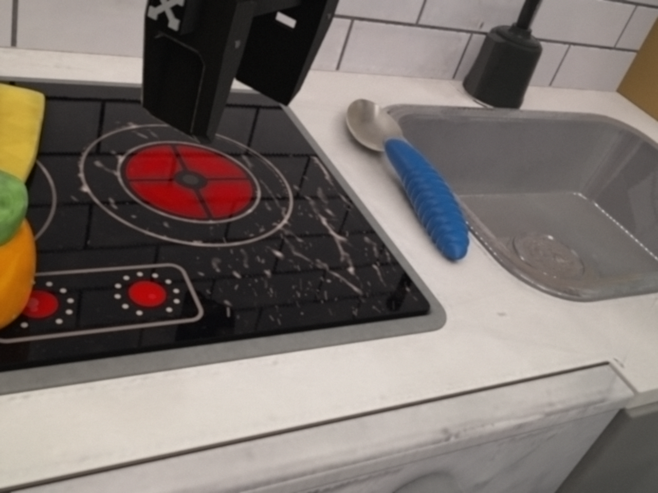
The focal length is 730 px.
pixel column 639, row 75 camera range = 61.6 centimeters
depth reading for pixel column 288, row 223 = 32.9 centimeters
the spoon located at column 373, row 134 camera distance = 42.9 centimeters
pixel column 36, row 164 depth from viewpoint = 31.0 centimeters
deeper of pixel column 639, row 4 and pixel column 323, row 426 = Pixel column 639, row 4
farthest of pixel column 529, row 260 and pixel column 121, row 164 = Pixel column 529, row 260
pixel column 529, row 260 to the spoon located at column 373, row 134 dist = 13.6 centimeters
